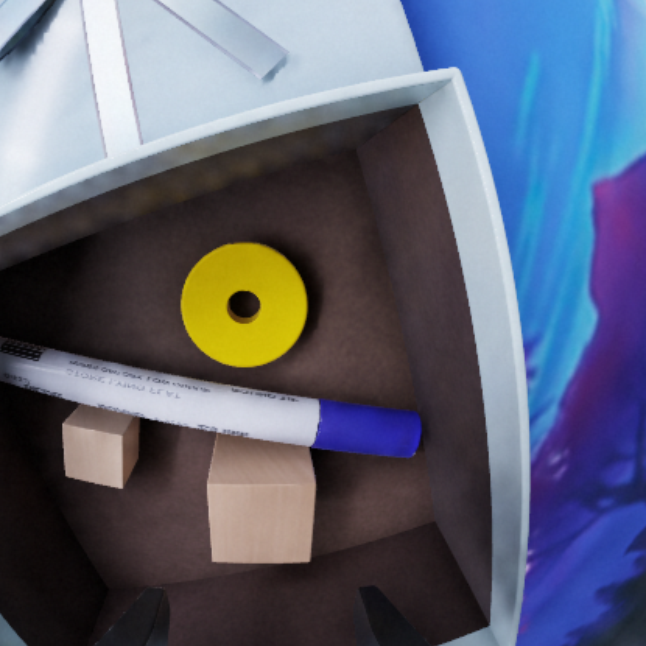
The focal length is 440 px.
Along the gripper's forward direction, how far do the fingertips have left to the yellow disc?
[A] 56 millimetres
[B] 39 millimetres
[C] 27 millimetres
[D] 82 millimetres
[A] 56 millimetres
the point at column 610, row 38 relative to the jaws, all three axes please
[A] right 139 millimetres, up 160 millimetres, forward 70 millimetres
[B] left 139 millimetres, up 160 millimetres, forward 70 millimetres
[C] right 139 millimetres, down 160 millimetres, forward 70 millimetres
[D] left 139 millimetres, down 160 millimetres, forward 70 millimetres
[A] right 139 millimetres, up 160 millimetres, forward 70 millimetres
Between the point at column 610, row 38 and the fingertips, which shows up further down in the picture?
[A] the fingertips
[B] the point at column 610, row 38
[A] the fingertips
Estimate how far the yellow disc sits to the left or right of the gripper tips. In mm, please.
left 4 millimetres
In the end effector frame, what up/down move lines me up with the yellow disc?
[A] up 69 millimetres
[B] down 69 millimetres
[A] up 69 millimetres
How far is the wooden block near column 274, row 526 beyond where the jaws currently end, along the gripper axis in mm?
30 millimetres
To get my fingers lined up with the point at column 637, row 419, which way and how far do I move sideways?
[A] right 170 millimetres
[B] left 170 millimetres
[A] right 170 millimetres
